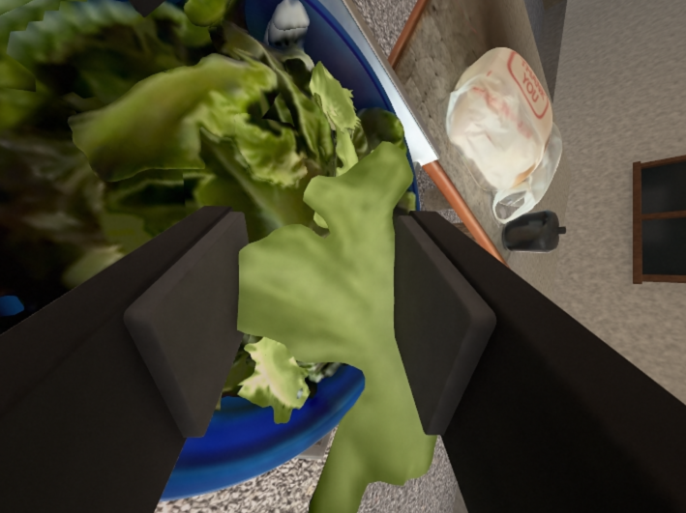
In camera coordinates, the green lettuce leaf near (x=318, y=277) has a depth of 60 millimetres.
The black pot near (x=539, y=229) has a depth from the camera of 795 millimetres.
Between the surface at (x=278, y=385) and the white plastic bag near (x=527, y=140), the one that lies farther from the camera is the white plastic bag near (x=527, y=140).
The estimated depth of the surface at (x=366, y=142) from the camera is 223 millimetres.
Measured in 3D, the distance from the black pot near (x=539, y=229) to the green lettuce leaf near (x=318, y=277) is 957 millimetres.
